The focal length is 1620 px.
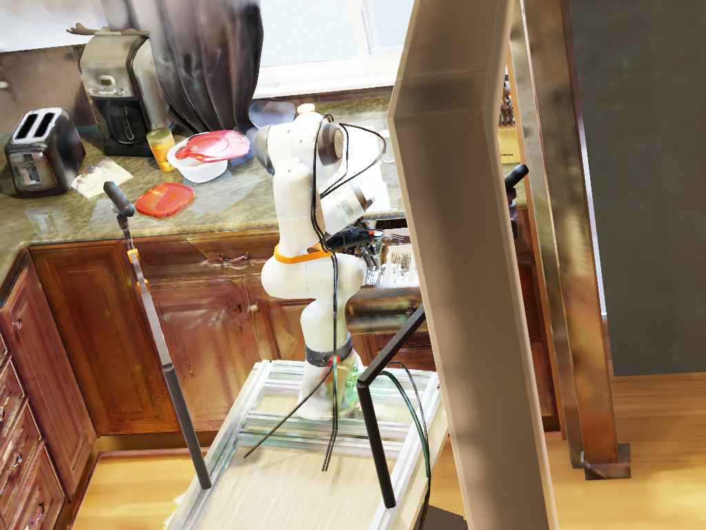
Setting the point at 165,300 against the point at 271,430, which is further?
the point at 165,300

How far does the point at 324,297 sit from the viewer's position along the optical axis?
12.957 feet

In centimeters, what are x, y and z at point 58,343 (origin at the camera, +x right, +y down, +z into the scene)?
(-91.1, 24.2, 499.4)

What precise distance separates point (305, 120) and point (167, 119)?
1.207 meters

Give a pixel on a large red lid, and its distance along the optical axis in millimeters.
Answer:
(229, 141), 4863 millimeters

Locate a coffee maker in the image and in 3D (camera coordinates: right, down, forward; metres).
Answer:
(122,123), at (-0.712, -0.438, 4.990)

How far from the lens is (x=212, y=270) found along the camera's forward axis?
477.8 cm

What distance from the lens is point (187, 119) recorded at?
5.032 meters

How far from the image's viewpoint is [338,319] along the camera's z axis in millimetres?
4012

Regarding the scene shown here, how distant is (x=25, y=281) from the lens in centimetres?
481.2

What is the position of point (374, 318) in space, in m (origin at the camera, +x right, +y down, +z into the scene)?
(0.059, 0.145, 4.396)

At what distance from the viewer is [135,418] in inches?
204.91

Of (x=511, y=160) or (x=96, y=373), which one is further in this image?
(x=96, y=373)

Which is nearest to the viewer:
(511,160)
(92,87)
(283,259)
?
(283,259)

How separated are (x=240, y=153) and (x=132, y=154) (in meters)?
0.427

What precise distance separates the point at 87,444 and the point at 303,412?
4.382 feet

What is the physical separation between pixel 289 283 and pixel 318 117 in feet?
1.353

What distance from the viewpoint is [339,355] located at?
13.285 feet

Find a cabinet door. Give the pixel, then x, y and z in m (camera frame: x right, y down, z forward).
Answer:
[100, 350], at (-0.788, 0.266, 5.039)

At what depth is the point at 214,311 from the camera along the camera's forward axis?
487.7 centimetres
